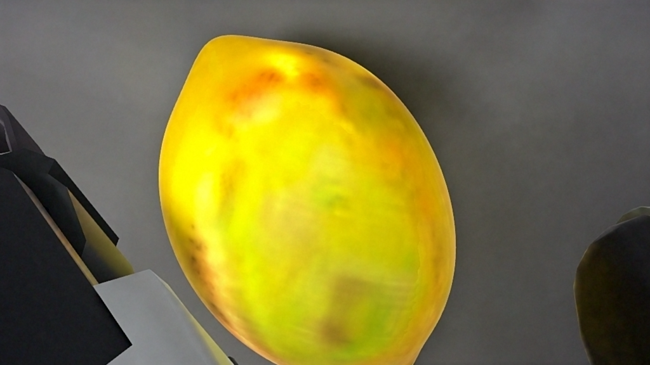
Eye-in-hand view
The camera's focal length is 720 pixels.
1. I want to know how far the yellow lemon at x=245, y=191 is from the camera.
~0.142 meters
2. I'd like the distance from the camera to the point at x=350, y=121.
~0.147 meters
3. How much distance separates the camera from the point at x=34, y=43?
~0.207 meters
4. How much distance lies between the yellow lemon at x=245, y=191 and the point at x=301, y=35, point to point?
~0.070 meters
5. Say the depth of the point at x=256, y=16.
~0.197 meters
